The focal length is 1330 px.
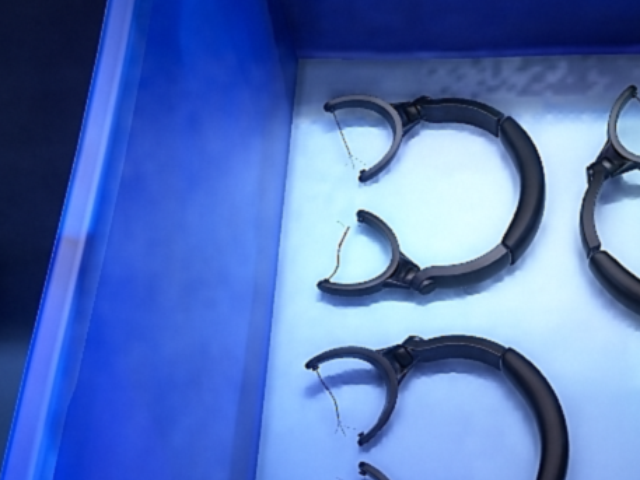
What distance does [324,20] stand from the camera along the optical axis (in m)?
1.057

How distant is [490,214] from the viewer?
1003 millimetres

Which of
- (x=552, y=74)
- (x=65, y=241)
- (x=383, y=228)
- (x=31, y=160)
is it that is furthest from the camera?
(x=31, y=160)

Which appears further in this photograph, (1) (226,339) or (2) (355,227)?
(2) (355,227)

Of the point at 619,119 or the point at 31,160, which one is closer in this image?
the point at 619,119

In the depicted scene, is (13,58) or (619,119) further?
(13,58)

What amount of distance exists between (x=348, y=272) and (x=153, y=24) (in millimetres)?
345

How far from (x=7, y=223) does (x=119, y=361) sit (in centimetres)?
94.9

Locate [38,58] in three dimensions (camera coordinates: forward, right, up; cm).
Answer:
(166.1, -35.2, 22.7)

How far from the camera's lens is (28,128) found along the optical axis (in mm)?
1609

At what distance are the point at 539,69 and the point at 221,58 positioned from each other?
0.339 m

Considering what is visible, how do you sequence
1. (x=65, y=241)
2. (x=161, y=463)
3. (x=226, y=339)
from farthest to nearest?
(x=226, y=339) → (x=161, y=463) → (x=65, y=241)

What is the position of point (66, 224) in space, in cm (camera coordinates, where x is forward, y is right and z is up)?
(60.2, -11.5, 0.7)

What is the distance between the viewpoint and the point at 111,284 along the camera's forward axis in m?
0.630

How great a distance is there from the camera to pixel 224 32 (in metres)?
0.831

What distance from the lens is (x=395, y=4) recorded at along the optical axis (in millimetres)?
1036

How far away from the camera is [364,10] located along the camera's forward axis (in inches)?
41.11

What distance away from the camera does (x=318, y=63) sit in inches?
43.14

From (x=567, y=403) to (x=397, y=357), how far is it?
4.83 inches

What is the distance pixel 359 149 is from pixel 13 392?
581mm

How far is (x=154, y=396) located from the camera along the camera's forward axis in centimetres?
68.8

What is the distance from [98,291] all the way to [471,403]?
1.276 feet

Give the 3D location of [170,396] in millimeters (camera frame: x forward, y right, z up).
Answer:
(716, -81, -85)
